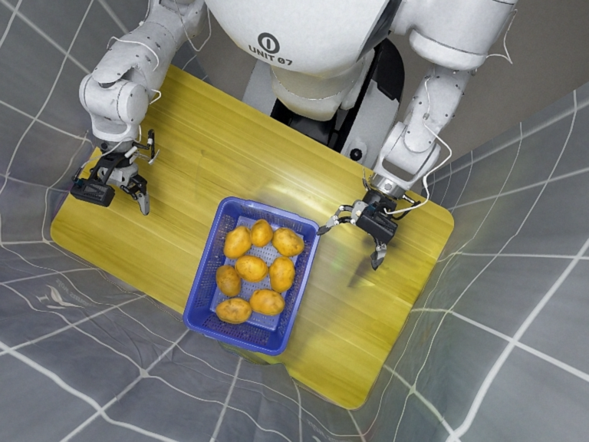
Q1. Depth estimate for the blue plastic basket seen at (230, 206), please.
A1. It's roughly 94.5 cm from the lens.

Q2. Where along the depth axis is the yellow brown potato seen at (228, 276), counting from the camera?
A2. Its depth is about 93.4 cm.

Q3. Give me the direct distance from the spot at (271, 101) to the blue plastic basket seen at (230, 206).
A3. It comes to 65.2 cm.

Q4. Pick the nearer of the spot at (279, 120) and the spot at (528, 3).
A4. The spot at (279, 120) is in front.

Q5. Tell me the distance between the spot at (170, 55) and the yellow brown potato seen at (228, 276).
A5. Roughly 52.4 cm in a straight line.

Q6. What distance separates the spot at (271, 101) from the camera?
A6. 143.2 cm or so.

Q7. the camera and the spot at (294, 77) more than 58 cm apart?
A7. yep

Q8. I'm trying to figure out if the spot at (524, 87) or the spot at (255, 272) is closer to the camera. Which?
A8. The spot at (255, 272) is in front.

